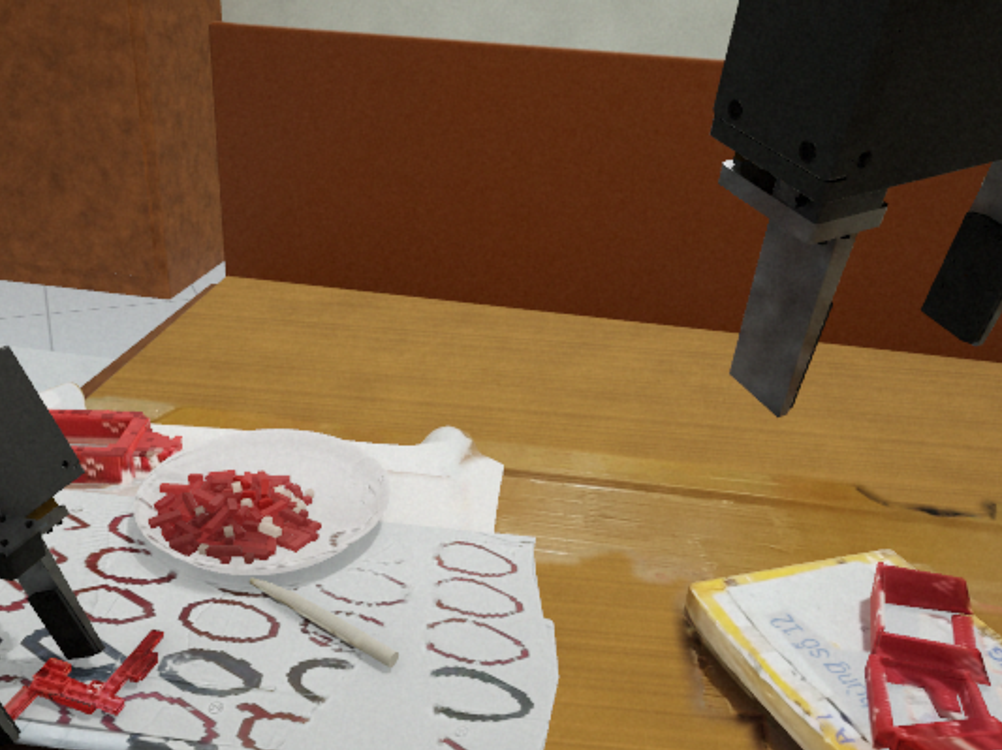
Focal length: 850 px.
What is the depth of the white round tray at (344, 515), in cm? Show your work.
Physical size ≈ 17.9 cm
Opposite edges: (135, 501), (389, 501)
Apparent size = 389 - 135 = 254 px
Depth = focal length × physical size / apparent size = 850 × 17.9 / 254 = 59.9 cm
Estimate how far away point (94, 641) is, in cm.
47.1
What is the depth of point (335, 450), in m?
0.68
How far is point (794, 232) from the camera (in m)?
0.22
